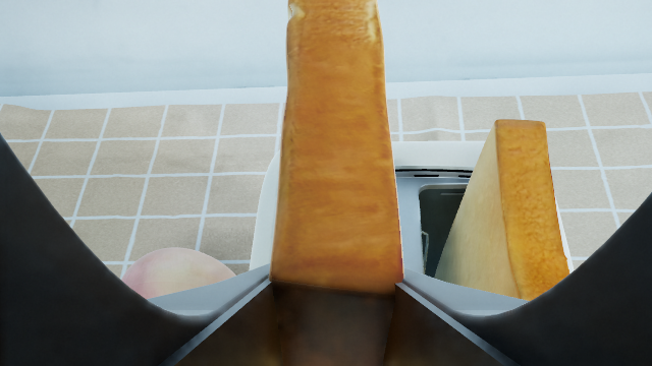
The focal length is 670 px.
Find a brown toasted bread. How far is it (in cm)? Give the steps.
Location: (358, 199)
Edges: (278, 183), (396, 183)
Apparent span = 396 - 278 = 118 px
Actual span: about 1.8 cm
Distance = focal length * actual span / apparent span = 670 * 1.8 / 118 = 10.2 cm
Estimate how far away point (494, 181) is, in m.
0.22
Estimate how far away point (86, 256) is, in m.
0.03
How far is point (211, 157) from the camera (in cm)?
51.7
